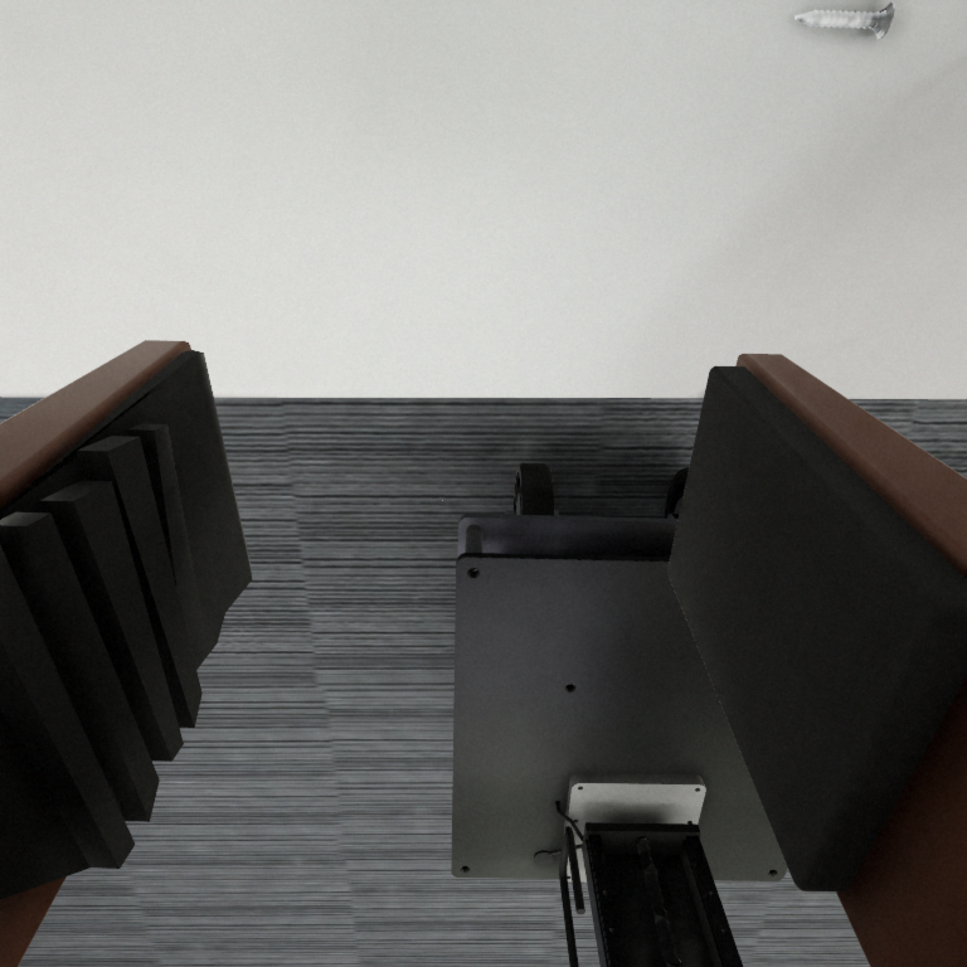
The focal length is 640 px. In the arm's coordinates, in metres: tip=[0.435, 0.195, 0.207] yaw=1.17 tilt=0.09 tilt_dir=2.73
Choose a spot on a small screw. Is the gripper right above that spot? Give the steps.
Small screw: pixel (870, 20)
Where the gripper would land: (473, 278)
Error right in the image ≈ 0.108 m
Error up in the image ≈ 0.072 m
Image right, in the arm's axes = (cos(yaw), sin(yaw)) = (cos(1.17), sin(1.17)) = (0.390, 0.921)
Image up, in the arm's axes = (-sin(yaw), cos(yaw)) = (-0.921, 0.390)
Move = error right × image right + error up × image up = 0.108 × (0.390, 0.921) + 0.072 × (-0.921, 0.390) = (-0.024, 0.128) m
Target = tip + move = (0.435, 0.195) + (-0.024, 0.128) = (0.411, 0.323) m
Length of the move = √((-0.024)² + 0.128²) = 0.130 m
Lined up (within 0.02 m)? 0.130 ≥ 0.02, so no
